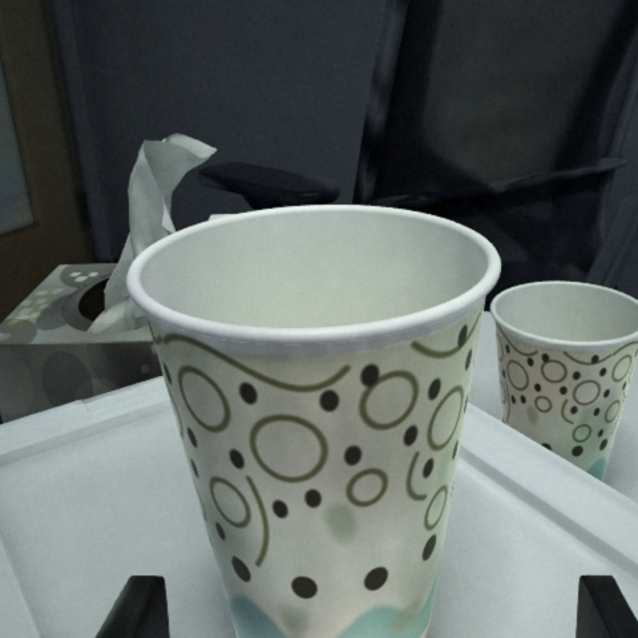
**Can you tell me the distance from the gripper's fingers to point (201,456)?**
4.8 cm

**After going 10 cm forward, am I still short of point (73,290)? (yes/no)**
yes

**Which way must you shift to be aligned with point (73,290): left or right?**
left

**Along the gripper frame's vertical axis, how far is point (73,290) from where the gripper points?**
1.8 cm up

